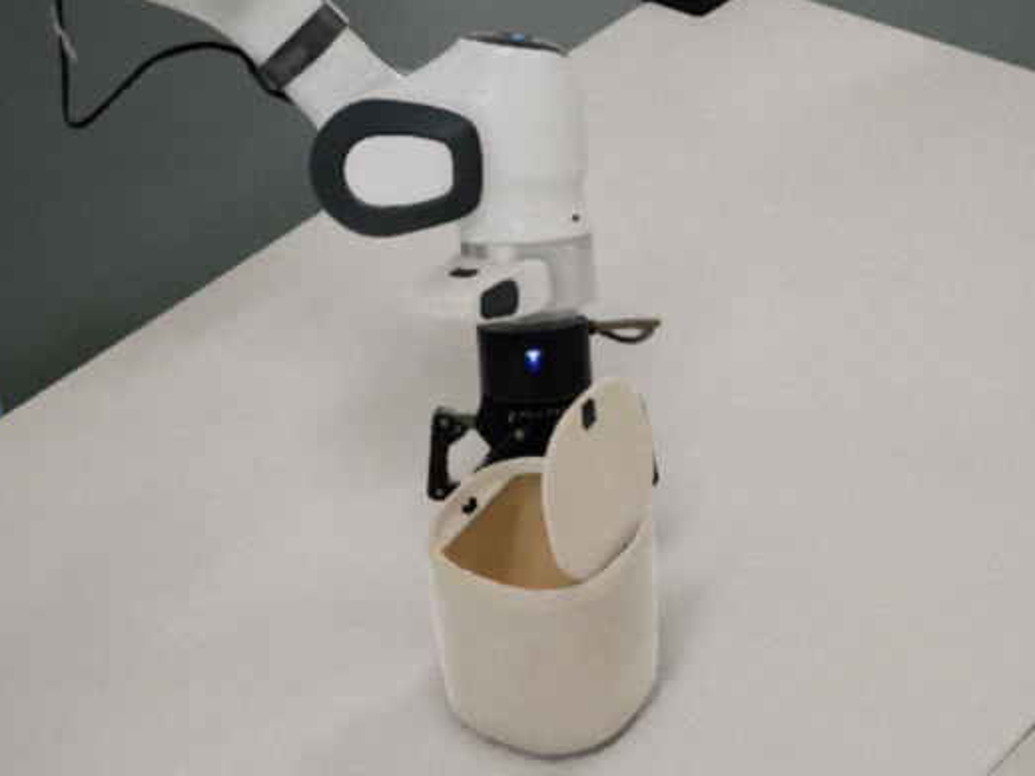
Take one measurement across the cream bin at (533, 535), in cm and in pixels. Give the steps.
Real size ≈ 14.2 cm
Edge pixels: (427, 569), (655, 563)
Apparent size = √((655 − 427)² + (569 − 563)²) = 228 px
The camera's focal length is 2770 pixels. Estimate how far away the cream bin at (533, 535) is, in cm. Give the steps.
Distance from the camera = focal length × real size / apparent size = 2770 × 14.2 / 228 = 172.5 cm
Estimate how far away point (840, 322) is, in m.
2.122
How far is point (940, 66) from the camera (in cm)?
243.6
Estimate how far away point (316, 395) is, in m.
2.077
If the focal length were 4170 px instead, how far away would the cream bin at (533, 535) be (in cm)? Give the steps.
Distance from the camera = focal length × real size / apparent size = 4170 × 14.2 / 228 = 259.7 cm
